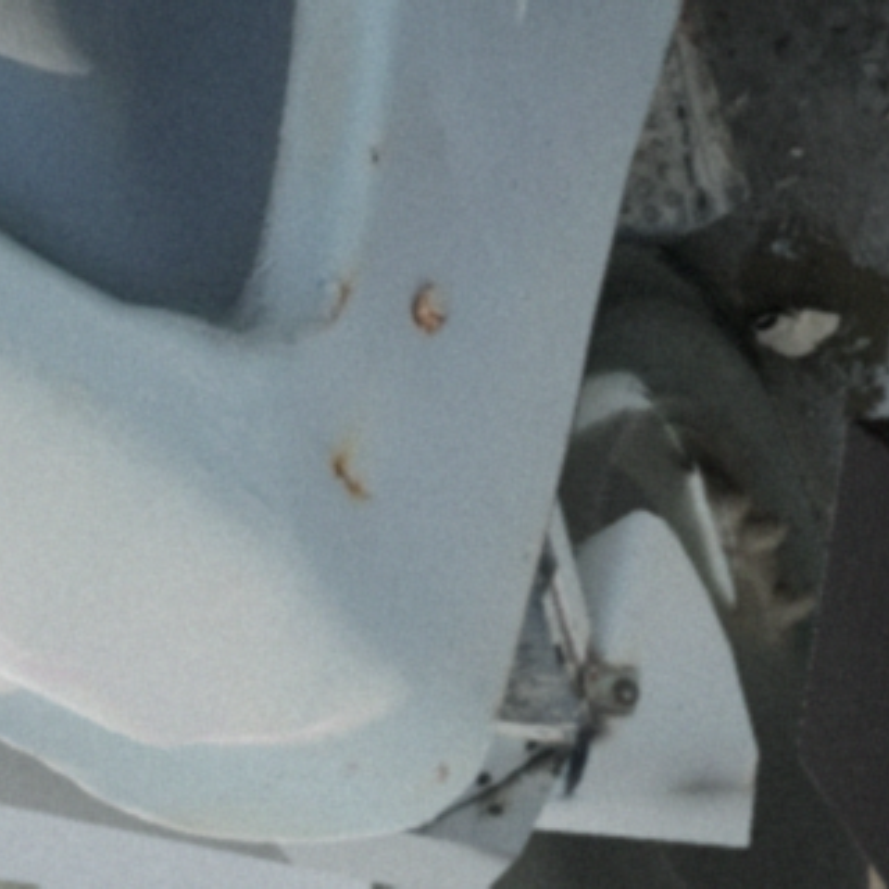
gripper-frame in-plane fingertip move to the spot at <618, 93>	right: 108 mm, up: 1 mm
remaining TCP advance to the spot at <618, 93>	343 mm
the spot at <540, 273> sideways correction	right: 74 mm
